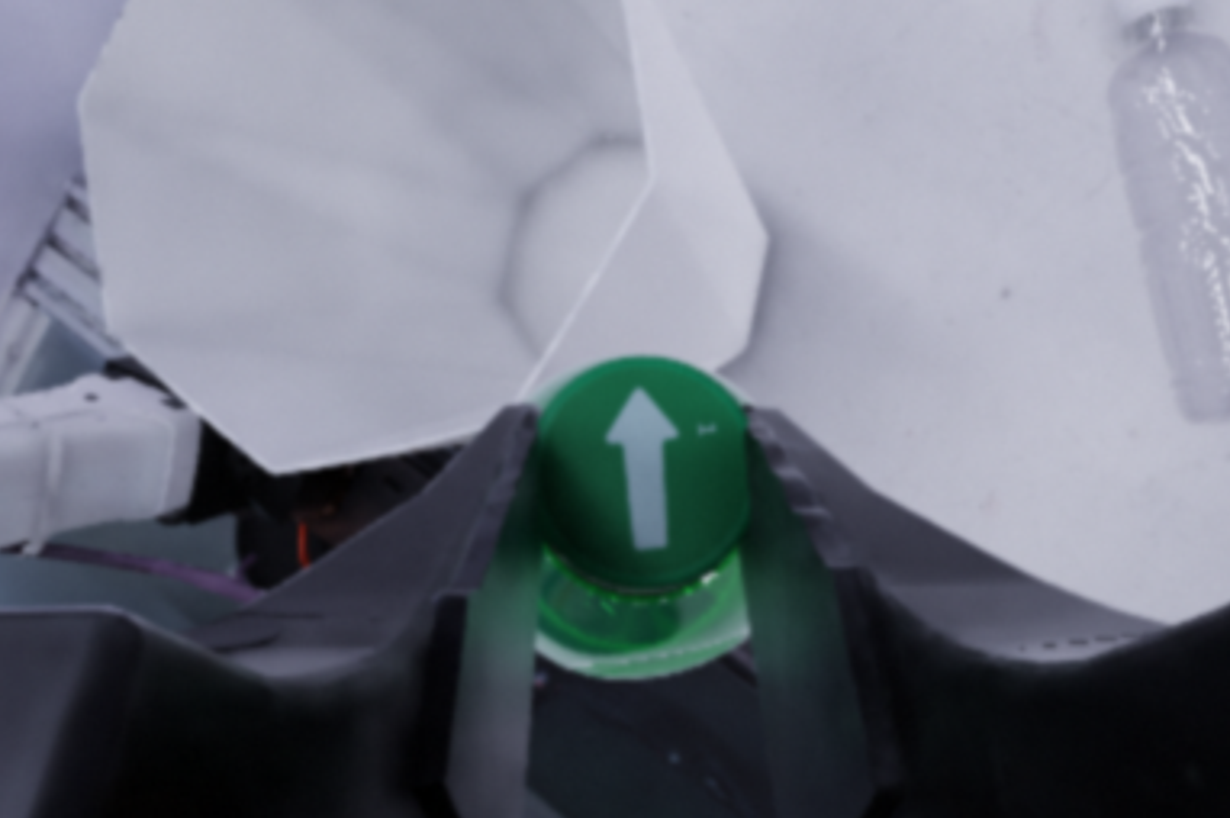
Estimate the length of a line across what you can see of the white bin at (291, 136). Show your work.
Physical span ≈ 22.0 cm
Edges: (90, 220), (676, 48)
Apparent span = √((676 - 90)² + (220 - 48)²) = 611 px
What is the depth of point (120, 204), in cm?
39.9
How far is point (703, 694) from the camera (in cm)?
60.1
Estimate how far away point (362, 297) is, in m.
0.521
